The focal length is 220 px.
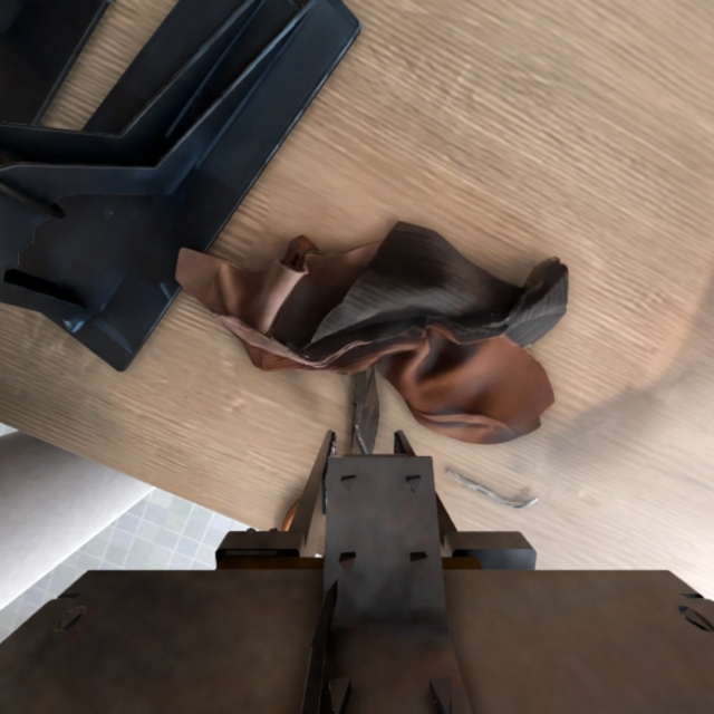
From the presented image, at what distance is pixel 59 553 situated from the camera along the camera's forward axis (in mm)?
223

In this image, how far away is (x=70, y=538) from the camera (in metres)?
0.229

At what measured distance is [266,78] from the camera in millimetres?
145

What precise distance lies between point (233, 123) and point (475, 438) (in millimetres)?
293

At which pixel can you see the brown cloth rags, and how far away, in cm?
(465, 301), 14.1 cm

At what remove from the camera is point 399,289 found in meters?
0.135

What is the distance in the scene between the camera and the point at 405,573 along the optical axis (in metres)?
0.049

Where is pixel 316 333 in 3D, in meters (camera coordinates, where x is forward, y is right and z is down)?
(0.144, -0.027, -0.016)

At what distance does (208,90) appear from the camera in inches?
5.71

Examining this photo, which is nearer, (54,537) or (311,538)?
(311,538)

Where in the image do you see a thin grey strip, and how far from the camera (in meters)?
(464, 482), 0.185 meters

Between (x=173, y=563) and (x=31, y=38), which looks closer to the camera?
(x=31, y=38)

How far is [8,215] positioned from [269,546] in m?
0.195

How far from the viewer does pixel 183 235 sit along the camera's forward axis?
158mm

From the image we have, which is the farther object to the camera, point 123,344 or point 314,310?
point 123,344

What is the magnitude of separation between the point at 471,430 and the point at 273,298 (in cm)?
18.0

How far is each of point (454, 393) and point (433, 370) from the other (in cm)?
2.3

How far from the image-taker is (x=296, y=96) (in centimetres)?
14.7

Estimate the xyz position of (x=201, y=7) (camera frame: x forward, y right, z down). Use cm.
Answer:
(13.8, -9.9, -22.3)
